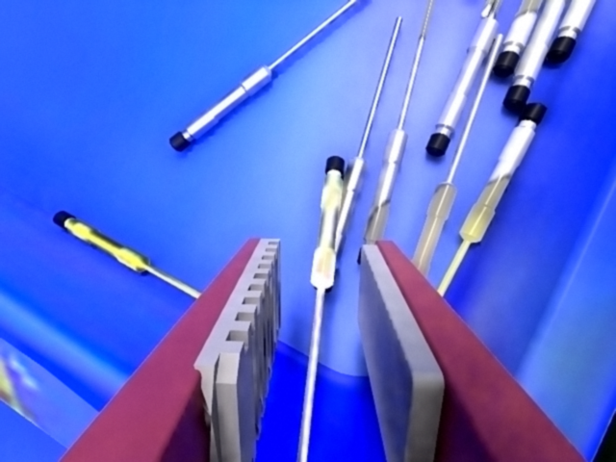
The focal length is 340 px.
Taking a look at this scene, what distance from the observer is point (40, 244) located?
0.118 metres

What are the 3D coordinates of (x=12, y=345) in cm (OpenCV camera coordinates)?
(-7.7, 3.0, 8.9)

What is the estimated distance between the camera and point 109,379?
81 millimetres

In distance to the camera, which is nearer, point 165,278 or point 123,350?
point 123,350

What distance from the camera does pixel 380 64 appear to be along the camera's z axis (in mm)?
111

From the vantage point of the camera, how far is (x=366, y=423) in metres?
0.088

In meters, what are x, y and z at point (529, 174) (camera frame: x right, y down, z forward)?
(0.058, -0.015, 0.088)

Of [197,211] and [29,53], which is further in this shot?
[29,53]

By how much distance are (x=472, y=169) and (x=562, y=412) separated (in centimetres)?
6.5

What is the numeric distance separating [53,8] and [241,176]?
116mm

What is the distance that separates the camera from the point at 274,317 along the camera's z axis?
0.065m

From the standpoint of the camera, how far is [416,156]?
10.6 centimetres

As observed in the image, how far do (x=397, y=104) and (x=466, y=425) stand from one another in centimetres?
10.0

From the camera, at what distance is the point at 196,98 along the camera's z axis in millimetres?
125

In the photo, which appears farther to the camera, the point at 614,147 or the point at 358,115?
the point at 358,115

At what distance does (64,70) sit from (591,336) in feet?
0.623

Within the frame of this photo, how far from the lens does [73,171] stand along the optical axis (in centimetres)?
13.3
